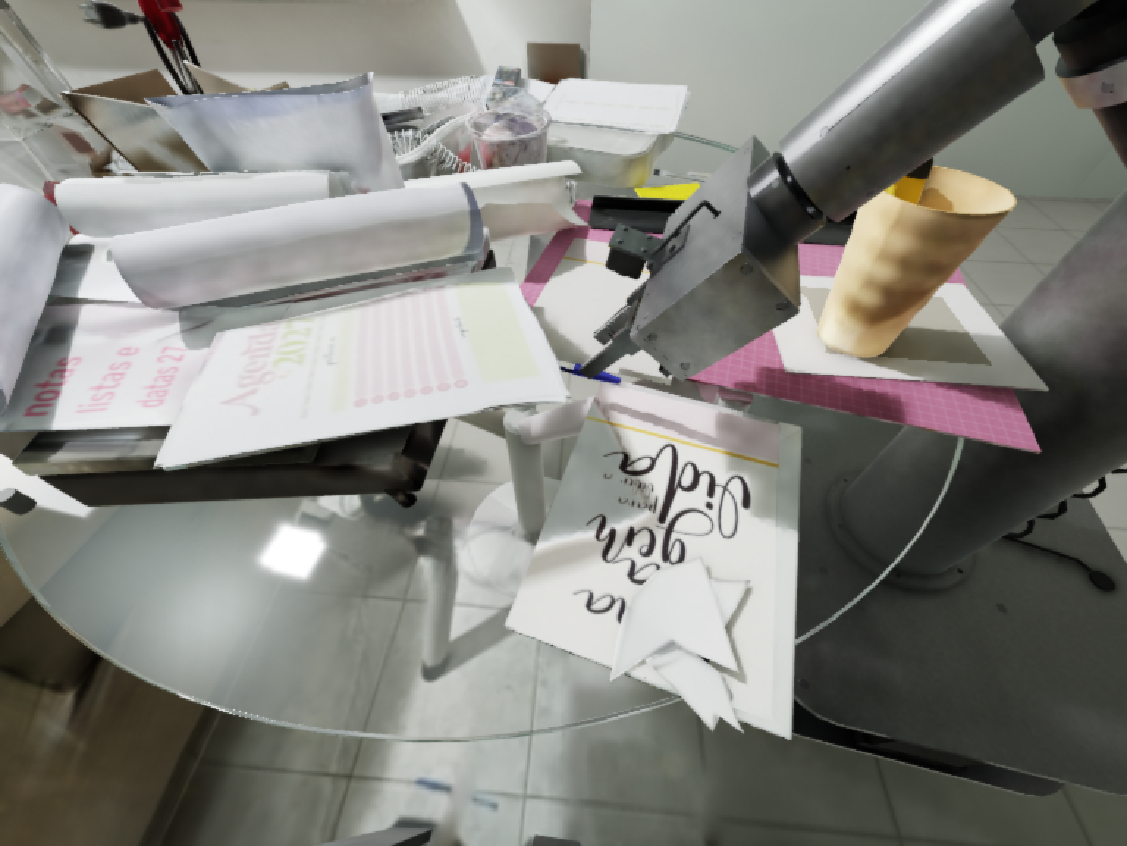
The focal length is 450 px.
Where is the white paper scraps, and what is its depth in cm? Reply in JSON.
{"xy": [671, 601], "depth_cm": 26.3}
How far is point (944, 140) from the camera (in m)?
0.189
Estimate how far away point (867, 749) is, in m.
0.606
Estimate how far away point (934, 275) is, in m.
0.330
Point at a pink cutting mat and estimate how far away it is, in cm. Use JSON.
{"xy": [734, 370], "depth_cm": 39.5}
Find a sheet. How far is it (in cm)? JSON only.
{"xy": [628, 488], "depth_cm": 31.7}
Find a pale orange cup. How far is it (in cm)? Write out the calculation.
Pixel: (878, 281)
Endpoints: (857, 213), (939, 287)
Apparent size = √((939 − 857)² + (287 − 213)²) = 110 px
Physical size ≈ 8.2 cm
Distance = focal length × physical size / apparent size = 450 × 8.2 / 110 = 33.5 cm
